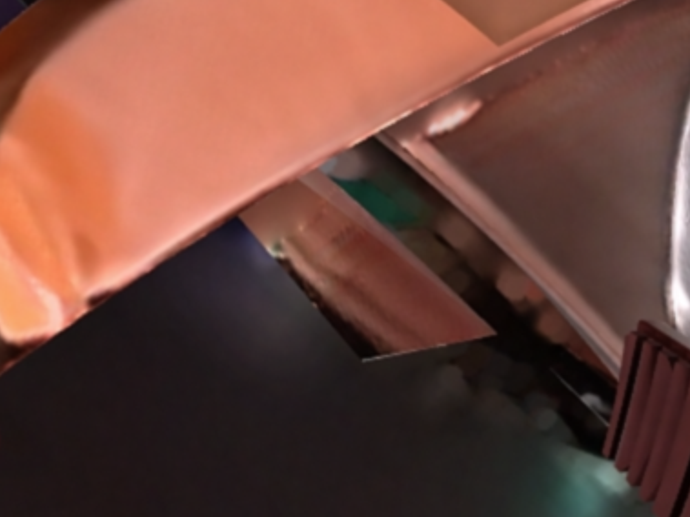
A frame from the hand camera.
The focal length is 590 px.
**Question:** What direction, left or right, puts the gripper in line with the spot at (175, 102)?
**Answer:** Left.

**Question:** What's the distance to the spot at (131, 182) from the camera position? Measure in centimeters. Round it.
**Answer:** 12cm.

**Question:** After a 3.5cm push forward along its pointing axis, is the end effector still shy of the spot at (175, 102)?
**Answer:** Yes.

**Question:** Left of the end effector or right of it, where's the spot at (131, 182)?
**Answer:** Left.

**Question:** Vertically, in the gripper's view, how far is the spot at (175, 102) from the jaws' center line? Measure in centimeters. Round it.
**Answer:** 4cm up.

